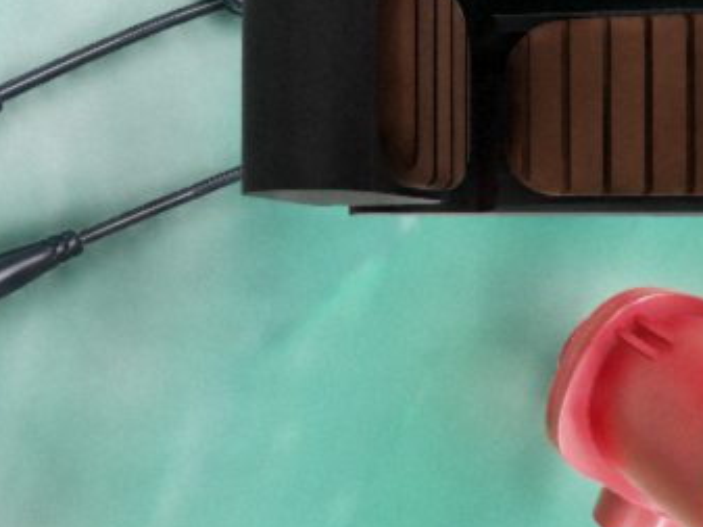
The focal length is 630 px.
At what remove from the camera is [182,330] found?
16.0 centimetres

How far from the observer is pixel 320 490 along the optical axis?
185mm

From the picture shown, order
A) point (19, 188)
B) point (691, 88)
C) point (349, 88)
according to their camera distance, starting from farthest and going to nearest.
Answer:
point (19, 188)
point (691, 88)
point (349, 88)

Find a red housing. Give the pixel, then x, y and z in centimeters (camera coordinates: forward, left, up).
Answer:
[643,415], at (15.3, -6.3, -3.3)

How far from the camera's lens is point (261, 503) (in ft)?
0.577

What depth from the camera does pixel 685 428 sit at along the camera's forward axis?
14.2 cm

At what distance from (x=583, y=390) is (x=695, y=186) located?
0.372ft

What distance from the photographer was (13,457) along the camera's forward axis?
0.142 m

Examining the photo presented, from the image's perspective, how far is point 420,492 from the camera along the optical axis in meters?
0.203

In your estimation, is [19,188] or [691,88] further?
[19,188]

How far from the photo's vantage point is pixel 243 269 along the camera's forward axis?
0.548 feet

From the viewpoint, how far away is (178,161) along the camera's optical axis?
6.12 inches

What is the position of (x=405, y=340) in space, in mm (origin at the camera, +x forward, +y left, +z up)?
(196, -15, -23)

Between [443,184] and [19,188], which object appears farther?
[19,188]

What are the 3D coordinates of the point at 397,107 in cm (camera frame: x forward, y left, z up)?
(4.8, -0.3, 1.2)

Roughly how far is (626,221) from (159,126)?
0.556ft

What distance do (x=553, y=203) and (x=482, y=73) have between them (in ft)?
0.055

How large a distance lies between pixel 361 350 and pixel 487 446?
0.190ft
